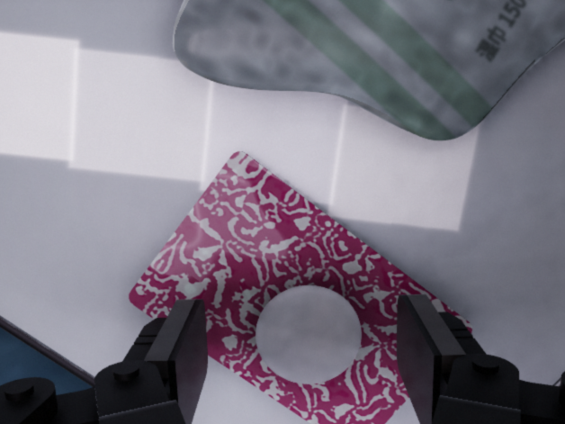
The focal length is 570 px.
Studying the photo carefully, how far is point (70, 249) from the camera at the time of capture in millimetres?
165

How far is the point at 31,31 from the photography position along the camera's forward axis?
15.2 centimetres

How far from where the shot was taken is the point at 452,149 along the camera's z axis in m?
0.158

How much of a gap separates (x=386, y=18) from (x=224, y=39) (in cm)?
4.0

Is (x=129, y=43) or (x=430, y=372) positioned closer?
(x=430, y=372)

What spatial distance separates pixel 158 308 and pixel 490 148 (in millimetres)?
104

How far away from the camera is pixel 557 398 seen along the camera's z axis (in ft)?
0.351

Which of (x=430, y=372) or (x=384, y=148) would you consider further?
(x=384, y=148)

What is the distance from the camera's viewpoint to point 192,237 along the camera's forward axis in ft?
0.531

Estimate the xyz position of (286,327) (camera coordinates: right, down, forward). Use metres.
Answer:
(0.001, 0.031, 0.155)

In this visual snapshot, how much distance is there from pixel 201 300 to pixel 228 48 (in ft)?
0.210

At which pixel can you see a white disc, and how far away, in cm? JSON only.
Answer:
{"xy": [325, 320], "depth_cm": 15.4}

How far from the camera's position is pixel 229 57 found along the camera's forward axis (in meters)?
0.138

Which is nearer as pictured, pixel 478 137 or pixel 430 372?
pixel 430 372

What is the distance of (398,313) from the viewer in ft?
0.502

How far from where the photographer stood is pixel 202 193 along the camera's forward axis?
16.1 cm

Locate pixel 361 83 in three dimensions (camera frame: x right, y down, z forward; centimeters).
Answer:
(2.0, -3.2, 14.4)

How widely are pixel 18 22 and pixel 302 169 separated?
0.085 metres
